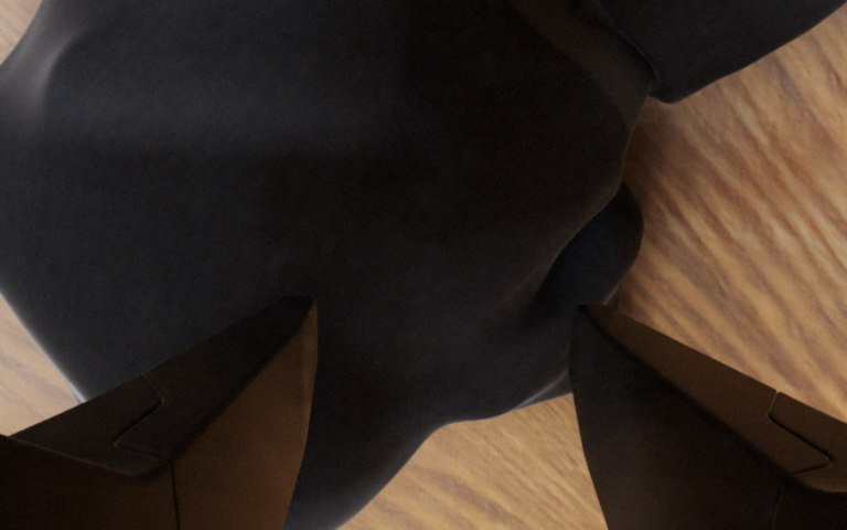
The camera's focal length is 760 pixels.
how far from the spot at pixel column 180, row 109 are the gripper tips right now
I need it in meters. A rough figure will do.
0.06 m
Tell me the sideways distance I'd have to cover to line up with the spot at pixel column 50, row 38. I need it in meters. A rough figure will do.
left: 0.07 m
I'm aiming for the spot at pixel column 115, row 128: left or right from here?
left
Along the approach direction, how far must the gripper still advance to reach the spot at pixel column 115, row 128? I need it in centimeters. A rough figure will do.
3 cm
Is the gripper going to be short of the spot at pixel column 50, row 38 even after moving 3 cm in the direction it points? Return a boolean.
true
